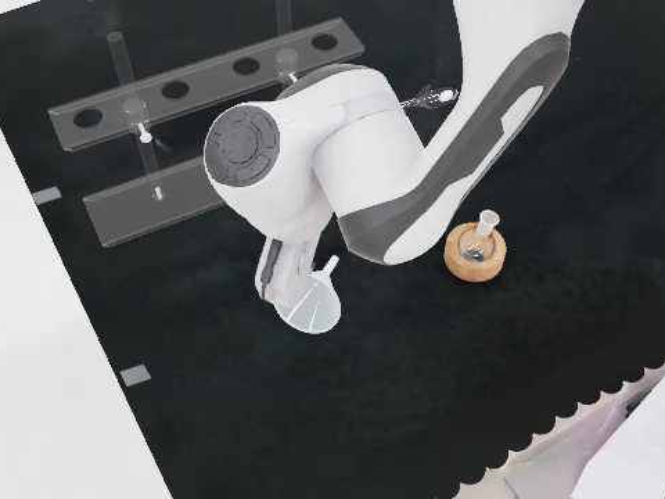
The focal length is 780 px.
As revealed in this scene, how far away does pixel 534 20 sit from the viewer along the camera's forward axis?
20.37 inches

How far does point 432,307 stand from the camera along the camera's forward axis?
1011mm

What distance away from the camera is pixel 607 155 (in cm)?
116.9

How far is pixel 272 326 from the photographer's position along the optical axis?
99.7cm

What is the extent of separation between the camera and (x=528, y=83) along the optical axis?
0.540 meters

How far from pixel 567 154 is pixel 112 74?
2.422 ft

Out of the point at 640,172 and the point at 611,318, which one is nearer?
the point at 611,318

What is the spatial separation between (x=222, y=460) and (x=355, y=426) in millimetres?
157

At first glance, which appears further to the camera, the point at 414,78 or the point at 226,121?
the point at 414,78

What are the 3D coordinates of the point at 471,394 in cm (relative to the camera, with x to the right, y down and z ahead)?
(16.8, 17.4, 93.6)

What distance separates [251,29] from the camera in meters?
1.355

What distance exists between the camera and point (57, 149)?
1188 mm

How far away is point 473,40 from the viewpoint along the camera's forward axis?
0.539 meters

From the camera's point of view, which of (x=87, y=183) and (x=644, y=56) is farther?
(x=644, y=56)

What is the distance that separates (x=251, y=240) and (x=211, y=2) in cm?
54.9

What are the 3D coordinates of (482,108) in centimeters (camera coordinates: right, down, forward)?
(10.7, -10.0, 55.4)

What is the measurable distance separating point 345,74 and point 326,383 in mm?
419
